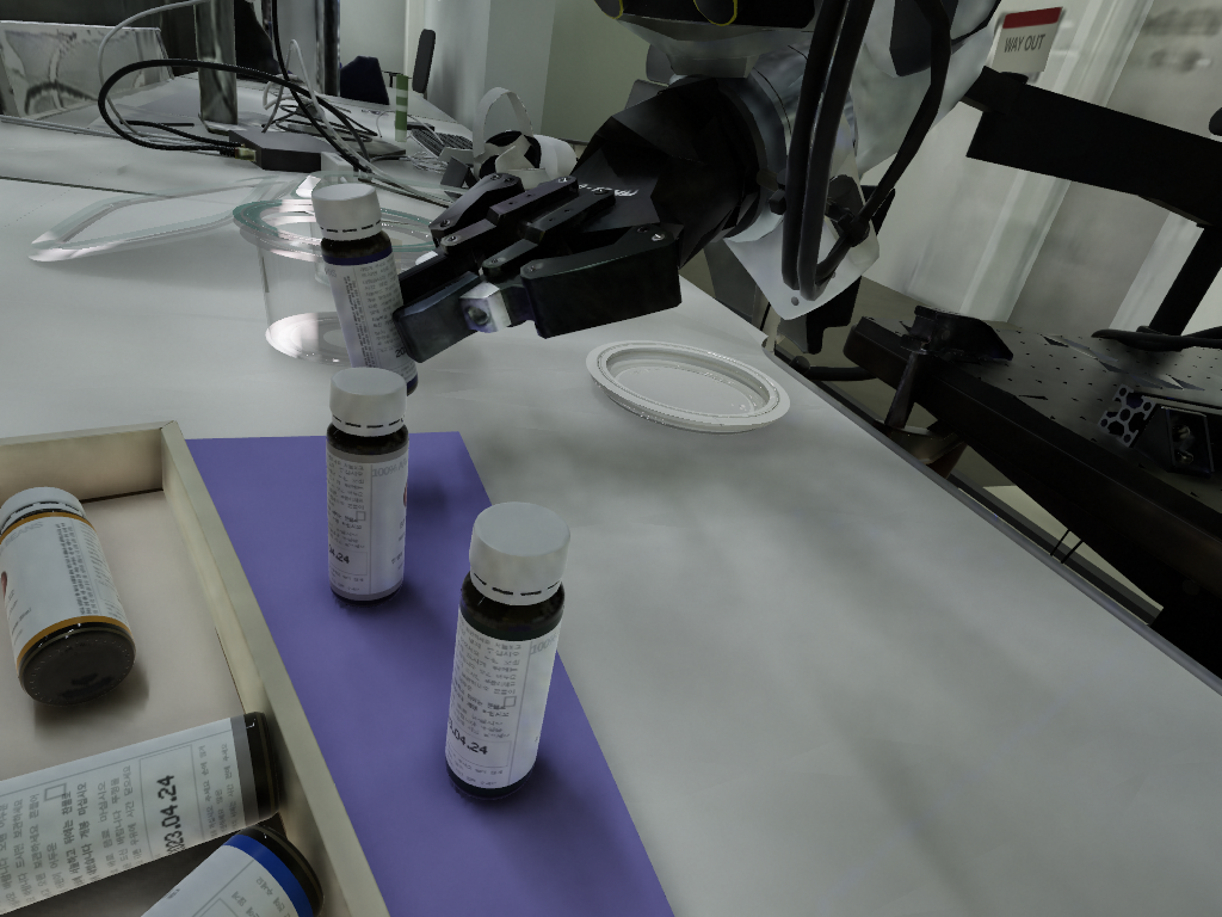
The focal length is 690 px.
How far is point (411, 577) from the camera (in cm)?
24.8
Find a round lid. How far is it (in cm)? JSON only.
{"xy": [661, 369], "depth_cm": 48.7}
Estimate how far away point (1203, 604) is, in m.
0.403
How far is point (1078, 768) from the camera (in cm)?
22.6
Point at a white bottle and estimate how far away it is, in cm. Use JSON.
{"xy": [374, 274], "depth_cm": 24.3}
